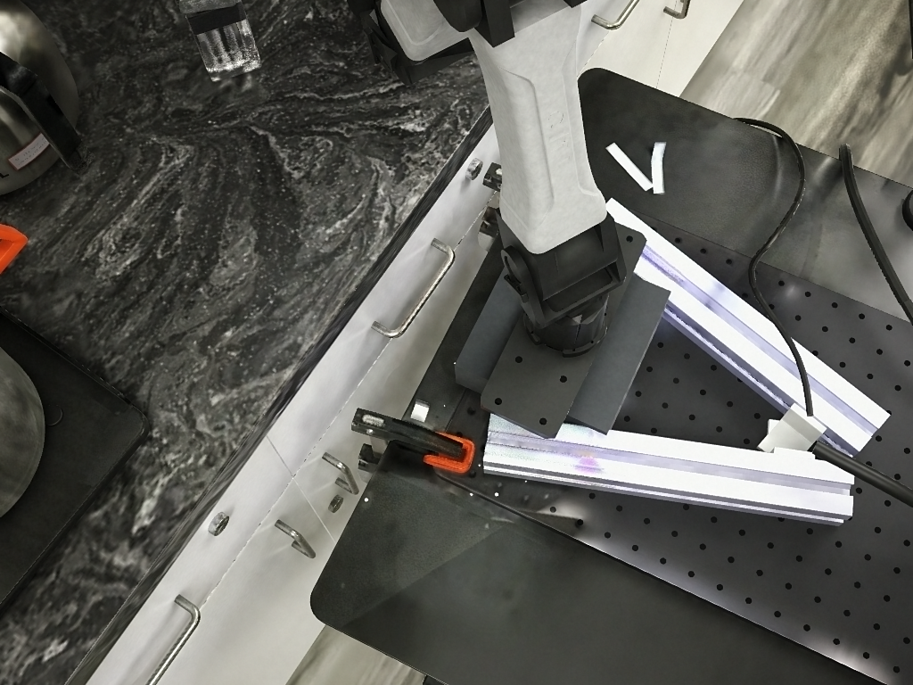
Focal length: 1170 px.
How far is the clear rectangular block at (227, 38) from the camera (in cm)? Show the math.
Physical size: about 4.7 cm
Opposite edges: (198, 48), (251, 31)
Size in pixels = sqrt((251 - 198)^2 + (48 - 31)^2) = 56 px
Distance from the camera = focal length * physical size / size in pixels = 1170 * 4.7 / 56 = 98.2 cm
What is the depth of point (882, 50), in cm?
203.3
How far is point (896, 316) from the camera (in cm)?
105.5
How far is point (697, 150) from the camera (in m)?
1.121
